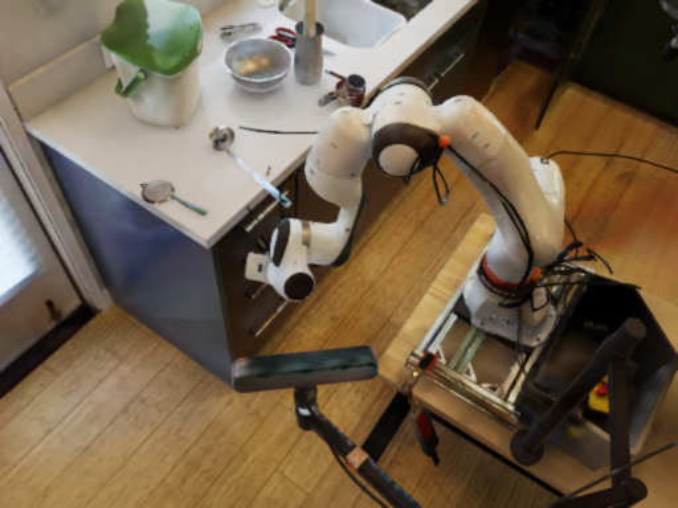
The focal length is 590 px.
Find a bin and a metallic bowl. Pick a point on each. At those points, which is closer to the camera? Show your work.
Bin: pixel (154, 46), depth ~ 138.2 cm
Metallic bowl: pixel (248, 70), depth ~ 170.9 cm
Comparison: 138.2 < 170.9
Closer to the camera: bin
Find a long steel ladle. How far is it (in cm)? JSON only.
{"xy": [223, 140], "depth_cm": 152.4}
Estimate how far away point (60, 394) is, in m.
2.04
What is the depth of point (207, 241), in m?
1.34
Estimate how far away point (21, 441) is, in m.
1.94
